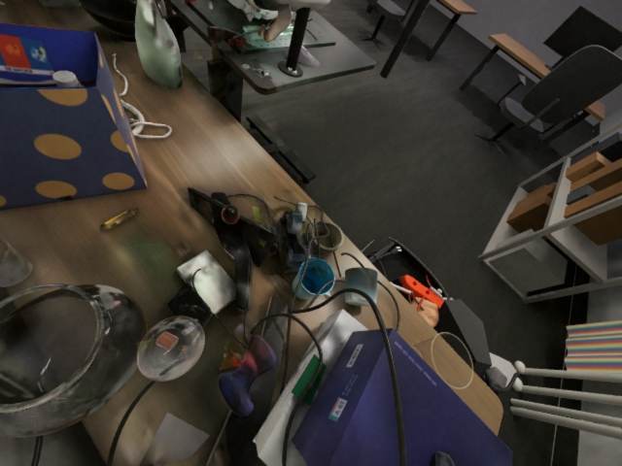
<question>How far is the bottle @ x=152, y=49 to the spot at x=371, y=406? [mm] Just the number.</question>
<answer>932</answer>
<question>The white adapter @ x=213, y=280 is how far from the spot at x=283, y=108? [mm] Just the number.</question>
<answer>1747</answer>
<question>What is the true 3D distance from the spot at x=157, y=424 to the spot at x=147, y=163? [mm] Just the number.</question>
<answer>543</answer>
